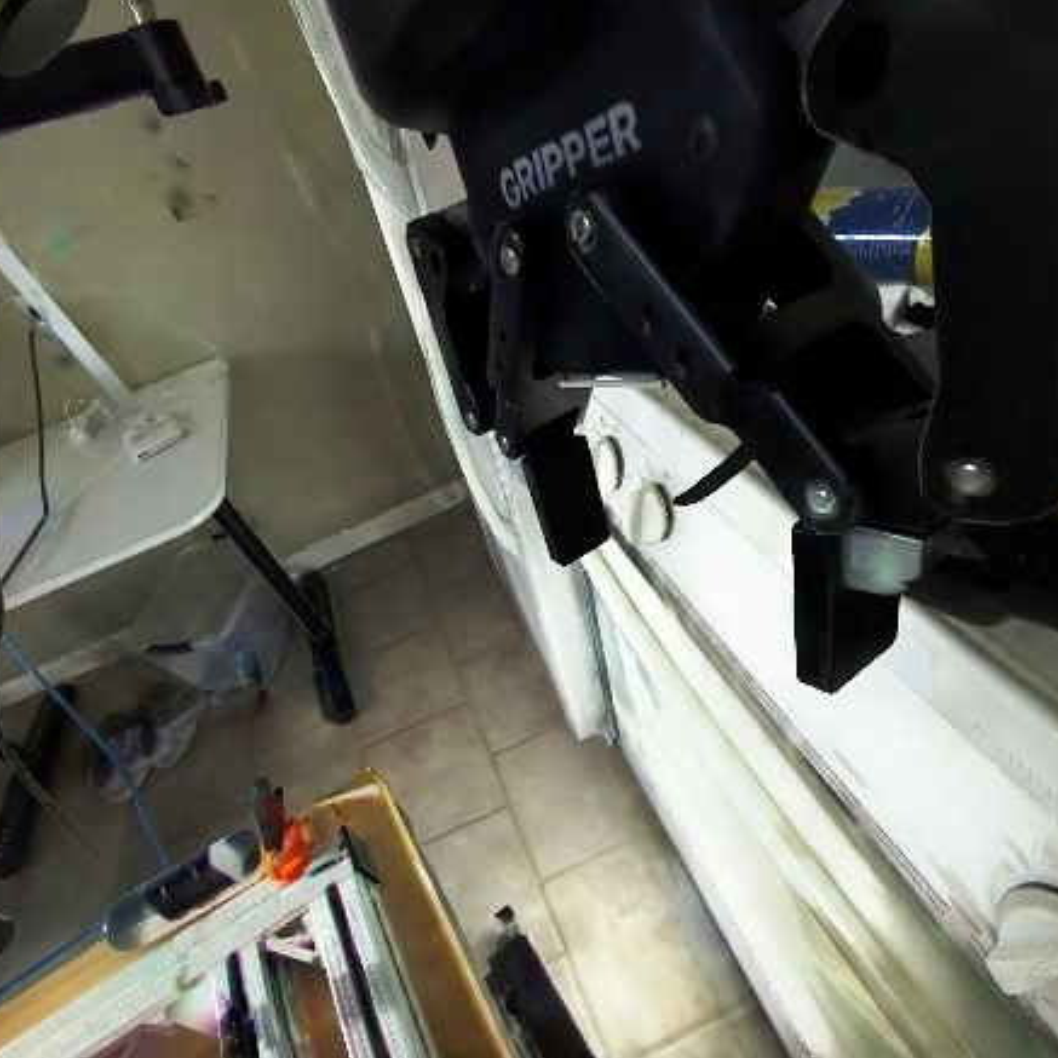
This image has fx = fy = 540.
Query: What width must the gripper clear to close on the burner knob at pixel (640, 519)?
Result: approx. 3.9 cm
